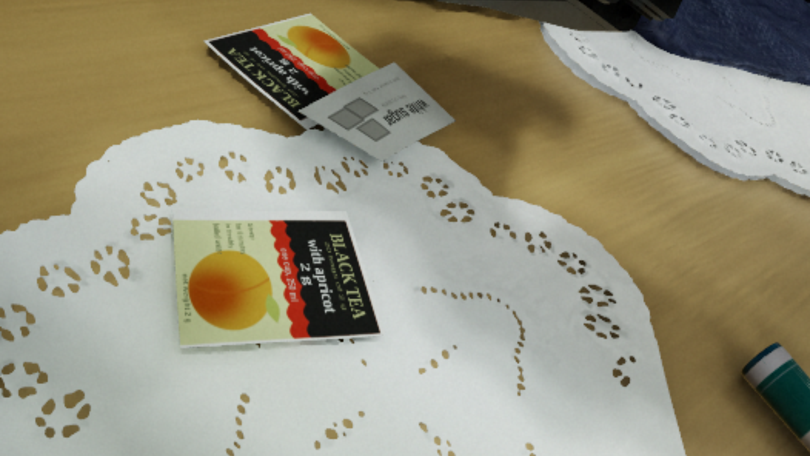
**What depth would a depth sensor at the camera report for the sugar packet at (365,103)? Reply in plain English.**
0.366 metres.

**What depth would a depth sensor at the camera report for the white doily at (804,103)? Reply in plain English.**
0.586 metres.

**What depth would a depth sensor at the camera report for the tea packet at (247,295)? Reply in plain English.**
0.273 metres.

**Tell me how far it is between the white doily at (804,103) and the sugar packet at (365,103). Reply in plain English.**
Approximately 0.338 metres.

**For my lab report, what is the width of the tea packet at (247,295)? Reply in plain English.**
About 0.062 metres, judging by the image.

